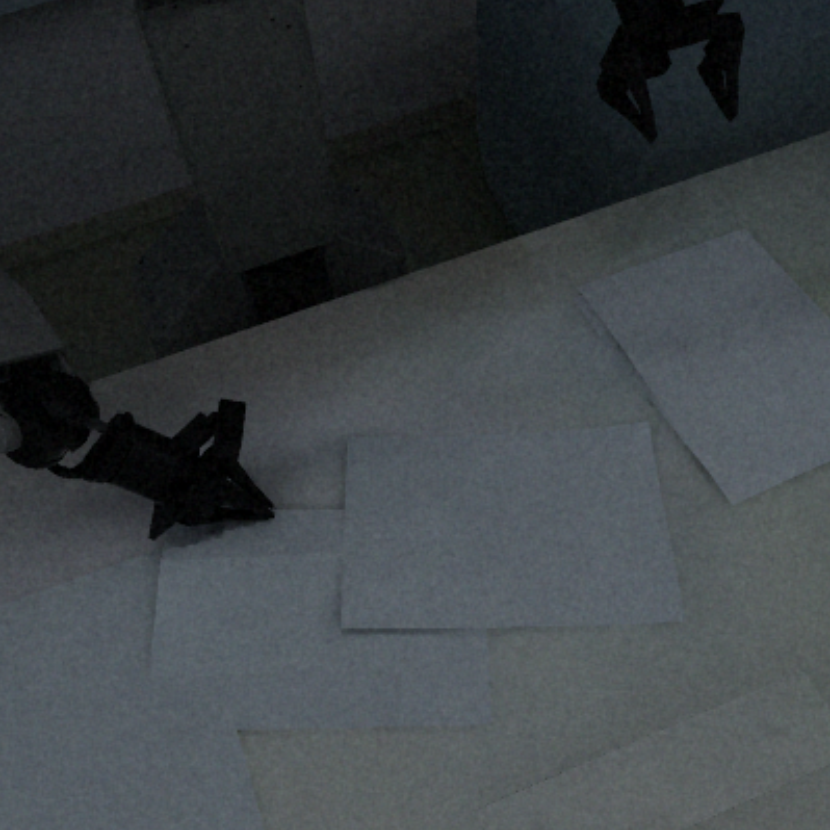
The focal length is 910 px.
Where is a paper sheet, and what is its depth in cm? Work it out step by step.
Pixel: (248, 577)
Endpoints: (311, 509), (316, 727)
Span in pixels = √((316 - 311)² + (727 - 509)²) = 218 px
Actual span ≈ 20.5 cm
Depth = focal length · actual span / span in pixels = 910 · 20.5 / 218 = 85.6 cm
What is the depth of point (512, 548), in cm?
82.9
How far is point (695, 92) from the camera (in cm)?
140.8
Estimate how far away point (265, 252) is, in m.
1.285
